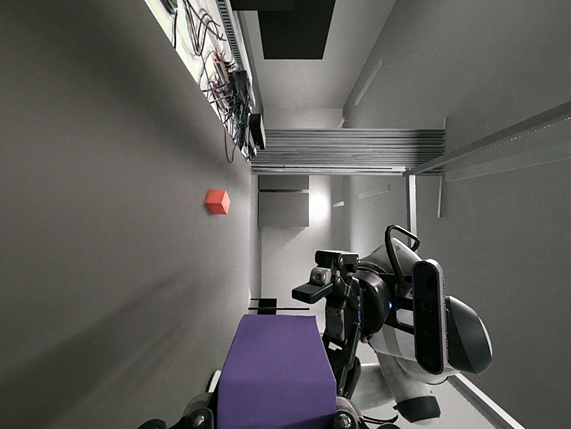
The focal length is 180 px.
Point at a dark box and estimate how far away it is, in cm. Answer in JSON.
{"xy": [257, 128], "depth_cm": 112.0}
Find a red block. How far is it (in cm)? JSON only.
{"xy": [215, 205], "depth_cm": 60.1}
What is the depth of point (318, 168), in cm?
135.4
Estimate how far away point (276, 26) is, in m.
0.90
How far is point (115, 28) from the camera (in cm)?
28.0
